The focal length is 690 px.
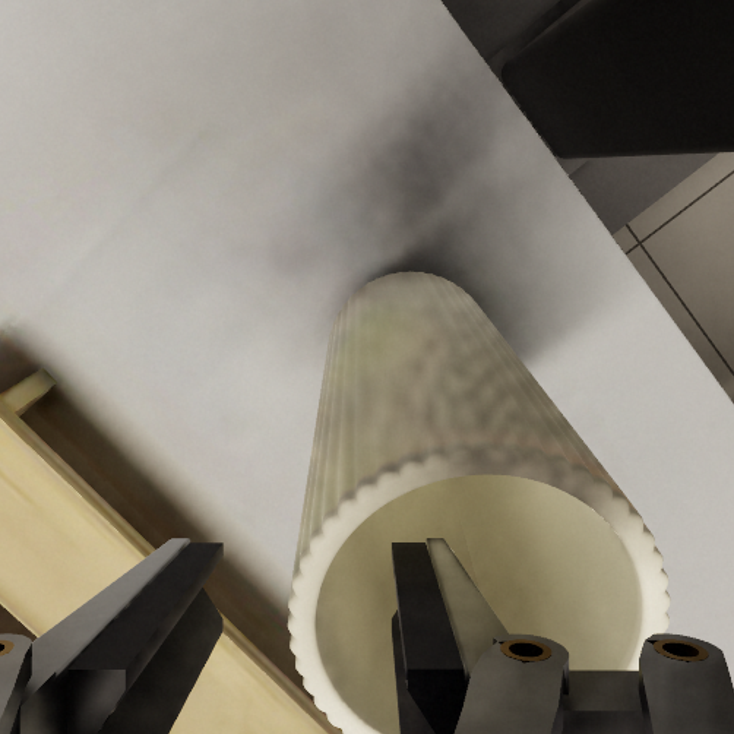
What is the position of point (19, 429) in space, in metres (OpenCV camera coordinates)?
(-0.145, 0.026, 0.288)

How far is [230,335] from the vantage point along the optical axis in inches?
12.98

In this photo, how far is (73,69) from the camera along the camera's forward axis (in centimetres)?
29.6

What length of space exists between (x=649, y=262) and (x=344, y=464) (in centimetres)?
103.1

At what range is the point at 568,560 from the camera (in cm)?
18.1

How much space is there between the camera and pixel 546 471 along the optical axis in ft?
0.42

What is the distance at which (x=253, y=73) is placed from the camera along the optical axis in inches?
11.68

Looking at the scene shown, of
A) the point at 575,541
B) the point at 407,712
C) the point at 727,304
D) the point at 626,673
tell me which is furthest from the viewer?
the point at 727,304

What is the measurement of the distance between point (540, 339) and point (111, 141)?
218mm

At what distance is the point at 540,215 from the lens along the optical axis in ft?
1.03

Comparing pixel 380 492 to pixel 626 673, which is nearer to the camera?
pixel 626 673

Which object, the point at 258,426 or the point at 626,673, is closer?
the point at 626,673

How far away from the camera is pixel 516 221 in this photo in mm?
315

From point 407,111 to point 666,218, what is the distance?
2.845 feet

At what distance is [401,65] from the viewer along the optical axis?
0.30 meters

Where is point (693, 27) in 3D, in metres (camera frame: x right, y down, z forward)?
(0.211, -0.219, 0.434)

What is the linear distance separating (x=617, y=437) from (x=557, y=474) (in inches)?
9.25

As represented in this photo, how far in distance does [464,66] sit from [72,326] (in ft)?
0.71

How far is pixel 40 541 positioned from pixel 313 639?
8.12 inches

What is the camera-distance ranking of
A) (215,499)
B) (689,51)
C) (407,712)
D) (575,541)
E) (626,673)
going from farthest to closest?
(689,51) > (215,499) > (575,541) > (407,712) > (626,673)

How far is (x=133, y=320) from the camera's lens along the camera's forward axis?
0.33 metres

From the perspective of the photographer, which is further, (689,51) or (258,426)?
(689,51)

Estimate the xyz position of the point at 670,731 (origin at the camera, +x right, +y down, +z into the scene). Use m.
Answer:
(0.028, 0.034, 0.066)
